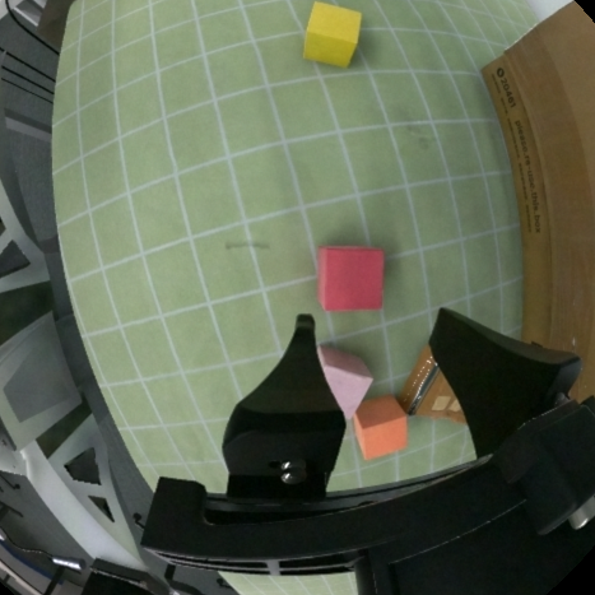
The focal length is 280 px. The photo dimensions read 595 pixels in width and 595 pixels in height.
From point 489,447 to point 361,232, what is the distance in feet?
0.498

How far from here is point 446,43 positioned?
154 millimetres

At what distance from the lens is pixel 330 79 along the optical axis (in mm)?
162

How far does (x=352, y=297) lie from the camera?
6.33 inches

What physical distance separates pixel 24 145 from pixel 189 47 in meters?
1.420

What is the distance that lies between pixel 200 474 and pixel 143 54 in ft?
1.256

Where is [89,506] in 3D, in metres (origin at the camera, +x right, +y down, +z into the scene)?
(-0.278, 0.296, 0.236)

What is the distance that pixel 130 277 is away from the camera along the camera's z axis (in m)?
0.184

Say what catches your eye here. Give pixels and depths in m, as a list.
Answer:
- orange cube block [380, 422]: 0.184 m
- yellow cube block [330, 46]: 0.136 m
- red cube block [354, 283]: 0.159 m

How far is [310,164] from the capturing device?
0.578 feet

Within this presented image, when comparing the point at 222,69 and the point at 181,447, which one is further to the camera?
the point at 181,447

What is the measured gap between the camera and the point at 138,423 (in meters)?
0.210

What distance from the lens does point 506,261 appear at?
0.200 meters

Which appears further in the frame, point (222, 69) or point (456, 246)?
point (456, 246)

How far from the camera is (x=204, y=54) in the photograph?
5.91 inches

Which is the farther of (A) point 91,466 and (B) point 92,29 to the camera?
(A) point 91,466

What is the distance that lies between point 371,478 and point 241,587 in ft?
1.215

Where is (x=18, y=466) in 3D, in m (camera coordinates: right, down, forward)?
(-0.481, 0.313, 0.252)
